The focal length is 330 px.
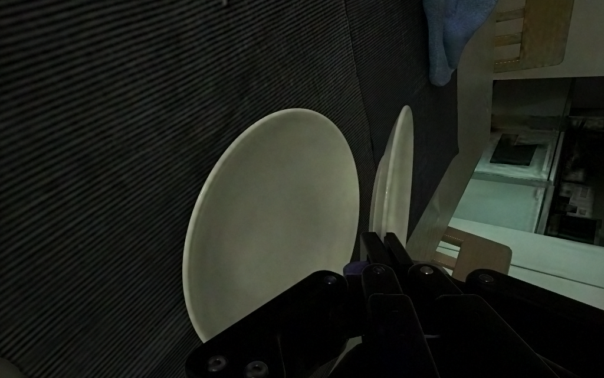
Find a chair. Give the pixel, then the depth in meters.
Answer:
(538,50), 0.877 meters

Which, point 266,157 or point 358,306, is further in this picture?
point 266,157

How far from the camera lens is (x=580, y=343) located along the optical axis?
91 millimetres

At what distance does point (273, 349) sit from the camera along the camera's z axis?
8.3 centimetres

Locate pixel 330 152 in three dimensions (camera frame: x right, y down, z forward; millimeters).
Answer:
(25, -32, 295)

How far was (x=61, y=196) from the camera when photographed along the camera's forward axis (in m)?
0.154

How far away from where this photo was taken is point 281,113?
8.83 inches

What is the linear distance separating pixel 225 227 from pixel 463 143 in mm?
666

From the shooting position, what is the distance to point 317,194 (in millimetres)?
304

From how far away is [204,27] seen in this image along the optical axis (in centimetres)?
19.8

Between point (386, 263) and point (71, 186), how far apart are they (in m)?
0.147

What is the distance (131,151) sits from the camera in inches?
6.92

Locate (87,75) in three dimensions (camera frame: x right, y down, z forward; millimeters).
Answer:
(-100, -53, 155)

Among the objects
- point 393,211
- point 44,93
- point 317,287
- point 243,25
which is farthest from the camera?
point 393,211

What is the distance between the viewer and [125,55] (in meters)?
0.166

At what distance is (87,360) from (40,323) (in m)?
0.035

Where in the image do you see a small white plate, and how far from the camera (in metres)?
[396,167], 0.240 metres

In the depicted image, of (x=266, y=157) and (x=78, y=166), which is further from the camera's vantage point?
(x=266, y=157)

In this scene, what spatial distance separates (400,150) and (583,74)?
66.26 inches
